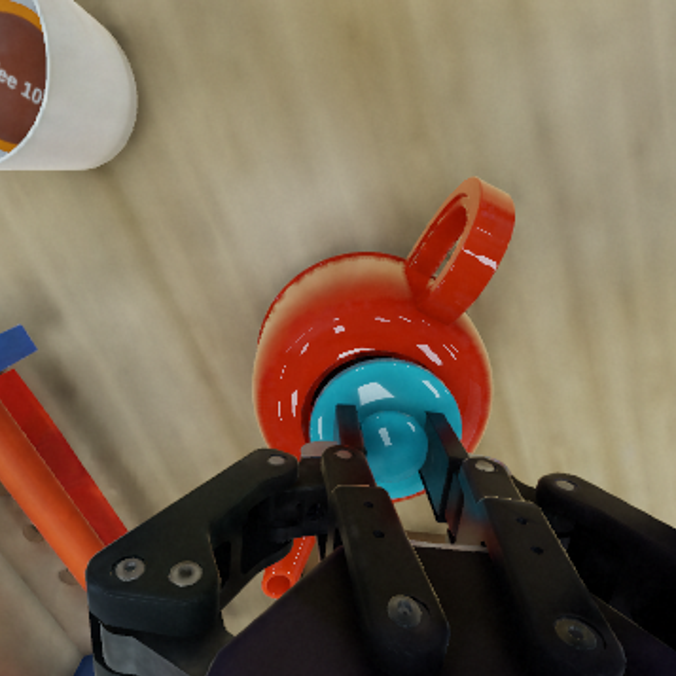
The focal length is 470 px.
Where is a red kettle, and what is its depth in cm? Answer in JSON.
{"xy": [383, 319], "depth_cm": 16.8}
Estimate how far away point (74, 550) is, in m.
0.235
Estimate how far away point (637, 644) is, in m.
0.076
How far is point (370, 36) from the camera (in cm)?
20.5
